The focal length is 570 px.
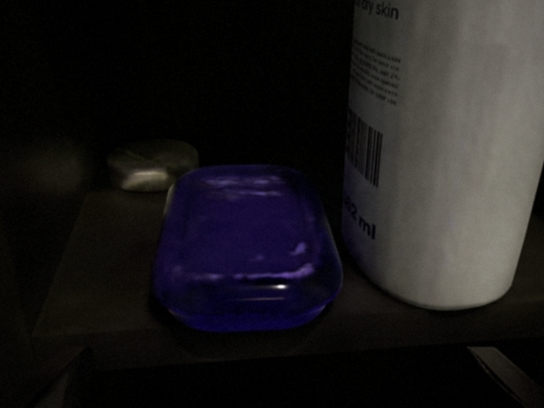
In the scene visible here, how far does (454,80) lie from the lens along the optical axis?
6.67 inches

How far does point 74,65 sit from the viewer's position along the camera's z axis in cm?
28.0

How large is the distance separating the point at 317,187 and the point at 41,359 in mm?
161

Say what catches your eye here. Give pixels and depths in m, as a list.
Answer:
- purple rounded block [243, 254]: 0.203 m

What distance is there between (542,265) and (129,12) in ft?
0.849

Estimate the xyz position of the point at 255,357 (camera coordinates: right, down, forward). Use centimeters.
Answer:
(-0.6, 5.6, 20.9)

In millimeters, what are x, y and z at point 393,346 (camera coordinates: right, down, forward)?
(46, 54, 215)

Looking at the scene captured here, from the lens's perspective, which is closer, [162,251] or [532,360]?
[162,251]

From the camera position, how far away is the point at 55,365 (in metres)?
0.114

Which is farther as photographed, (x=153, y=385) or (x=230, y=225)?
(x=153, y=385)

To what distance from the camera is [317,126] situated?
380 mm

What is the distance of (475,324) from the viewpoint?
215mm

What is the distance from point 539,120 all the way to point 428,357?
0.317m

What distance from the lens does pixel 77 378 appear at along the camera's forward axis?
0.381ft

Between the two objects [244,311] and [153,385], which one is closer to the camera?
[244,311]

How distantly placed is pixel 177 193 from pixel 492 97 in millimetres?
134

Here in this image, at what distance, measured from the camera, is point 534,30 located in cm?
16.3

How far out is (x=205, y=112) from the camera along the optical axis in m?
0.367
